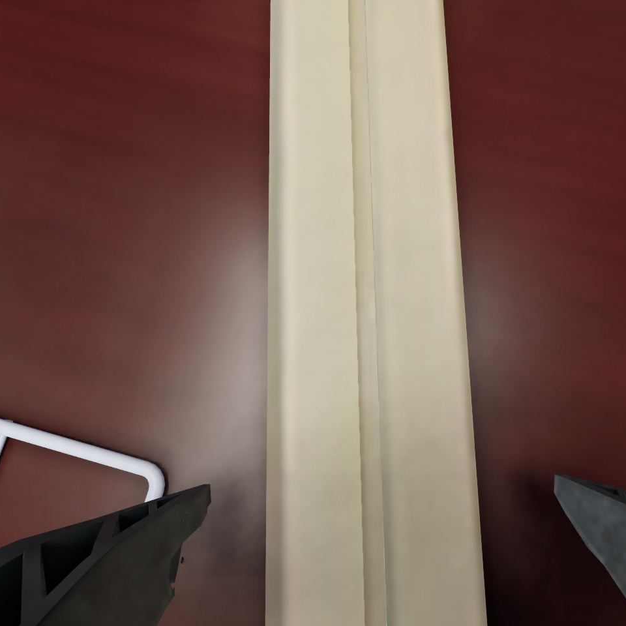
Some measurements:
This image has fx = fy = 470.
<question>Tell me the sideways offset of the white wire grid panel at pixel <152, 477> relative to the end effector.</question>
<answer>left 6.4 cm</answer>
<question>Robot, how far up or down in your own frame do you need to shift to line up with point <392, 37>?</question>
<answer>up 11.7 cm</answer>
<question>Is point <152, 70> positioned less than 8 cm from the arm's fingertips? Return a boolean.</question>
<answer>false</answer>
<question>How far forward, along the gripper's axis, is the white wire grid panel at pixel <152, 477> from the tips of the jaws?</question>
<answer>~2.6 cm</answer>
